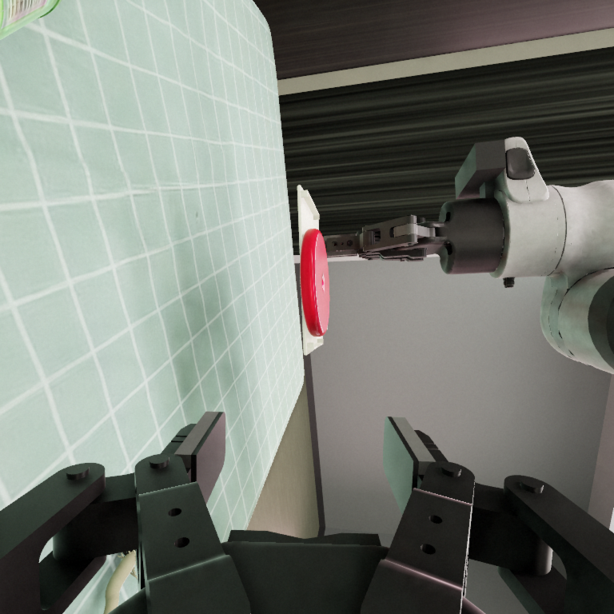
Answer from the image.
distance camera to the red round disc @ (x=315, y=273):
30 cm
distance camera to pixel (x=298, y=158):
133 cm
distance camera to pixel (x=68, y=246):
23 cm
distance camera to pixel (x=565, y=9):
82 cm
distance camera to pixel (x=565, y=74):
105 cm
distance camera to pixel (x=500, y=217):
34 cm
